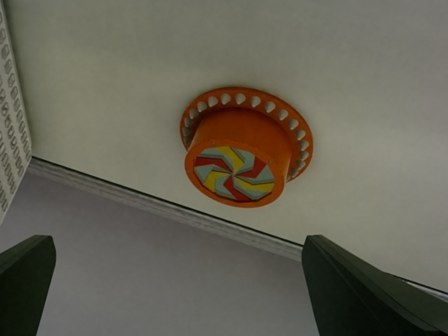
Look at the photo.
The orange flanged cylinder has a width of 0.070 meters.
